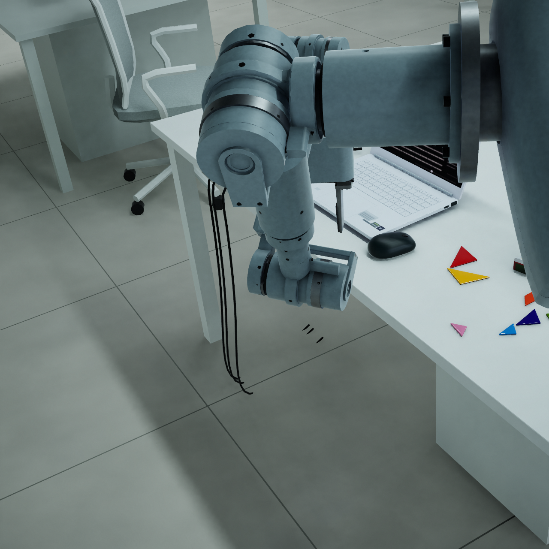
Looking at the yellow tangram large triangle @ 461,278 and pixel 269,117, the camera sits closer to pixel 269,117.
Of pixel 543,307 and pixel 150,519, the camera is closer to pixel 543,307.
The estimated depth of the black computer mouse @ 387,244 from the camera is 1.56 m.
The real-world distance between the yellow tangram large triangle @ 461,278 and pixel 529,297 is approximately 0.13 m.
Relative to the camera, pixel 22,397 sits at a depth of 2.50 m.
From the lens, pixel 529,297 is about 1.41 m away.
